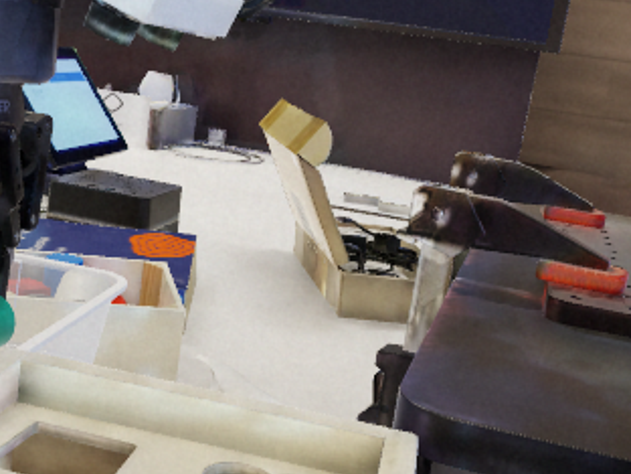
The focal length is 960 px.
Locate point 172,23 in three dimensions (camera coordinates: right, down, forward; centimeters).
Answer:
(-5.6, -8.3, 37.4)

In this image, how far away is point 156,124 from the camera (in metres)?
1.880

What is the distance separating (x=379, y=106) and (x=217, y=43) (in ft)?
1.250

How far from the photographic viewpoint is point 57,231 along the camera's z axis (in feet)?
2.997

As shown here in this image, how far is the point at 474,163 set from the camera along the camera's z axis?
67.7 cm

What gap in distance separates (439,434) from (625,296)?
0.204 m

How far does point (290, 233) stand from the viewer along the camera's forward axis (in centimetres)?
129.8

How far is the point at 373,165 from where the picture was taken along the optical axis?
6.759 feet

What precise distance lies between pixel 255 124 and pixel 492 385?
1804mm

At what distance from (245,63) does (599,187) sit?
2.801ft

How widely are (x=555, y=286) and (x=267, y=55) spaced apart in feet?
5.500

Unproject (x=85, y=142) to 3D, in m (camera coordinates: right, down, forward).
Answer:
(-0.324, -0.133, 1.347)

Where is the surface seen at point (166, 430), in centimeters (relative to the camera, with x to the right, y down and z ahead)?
(-4.8, 6.2, 30.5)

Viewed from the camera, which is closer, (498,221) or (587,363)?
(587,363)

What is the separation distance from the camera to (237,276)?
1.032 metres

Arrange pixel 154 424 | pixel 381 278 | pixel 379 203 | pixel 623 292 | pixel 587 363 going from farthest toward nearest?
pixel 379 203, pixel 381 278, pixel 623 292, pixel 587 363, pixel 154 424

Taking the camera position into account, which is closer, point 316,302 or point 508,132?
point 316,302

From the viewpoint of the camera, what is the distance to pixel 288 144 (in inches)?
37.35

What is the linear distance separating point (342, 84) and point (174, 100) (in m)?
0.382

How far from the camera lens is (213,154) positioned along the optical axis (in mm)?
1964

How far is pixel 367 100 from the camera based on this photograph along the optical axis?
2.041 metres

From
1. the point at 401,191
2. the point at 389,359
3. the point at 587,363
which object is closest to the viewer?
the point at 587,363
